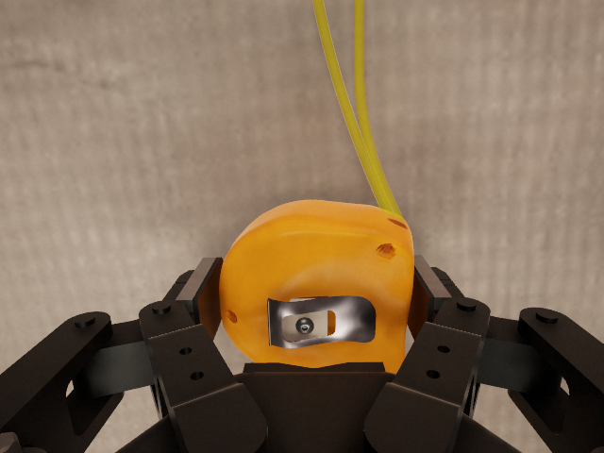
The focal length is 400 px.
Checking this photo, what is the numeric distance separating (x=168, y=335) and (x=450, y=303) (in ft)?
0.242

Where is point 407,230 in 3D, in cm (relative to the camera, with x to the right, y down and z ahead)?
(3.4, 0.1, 13.1)

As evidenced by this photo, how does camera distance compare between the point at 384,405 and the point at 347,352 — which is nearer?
the point at 384,405

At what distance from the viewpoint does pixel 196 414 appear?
0.063m

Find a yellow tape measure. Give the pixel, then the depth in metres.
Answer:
[304,297], 0.127 metres

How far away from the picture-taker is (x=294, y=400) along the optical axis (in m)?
0.077

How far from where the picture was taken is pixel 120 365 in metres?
0.105

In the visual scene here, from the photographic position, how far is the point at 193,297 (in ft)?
0.389

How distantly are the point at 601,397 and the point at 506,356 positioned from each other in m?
0.026

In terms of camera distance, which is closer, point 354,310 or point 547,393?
point 547,393

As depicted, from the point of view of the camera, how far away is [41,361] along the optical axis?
0.089m

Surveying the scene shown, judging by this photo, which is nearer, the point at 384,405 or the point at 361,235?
the point at 384,405

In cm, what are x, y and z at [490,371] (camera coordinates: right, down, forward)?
(4.9, 3.8, 10.5)

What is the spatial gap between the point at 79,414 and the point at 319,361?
0.072 m

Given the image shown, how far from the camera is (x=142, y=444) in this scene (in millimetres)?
68

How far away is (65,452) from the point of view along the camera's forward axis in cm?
8.8

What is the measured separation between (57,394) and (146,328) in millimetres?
23

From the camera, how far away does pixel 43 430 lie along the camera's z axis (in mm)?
81
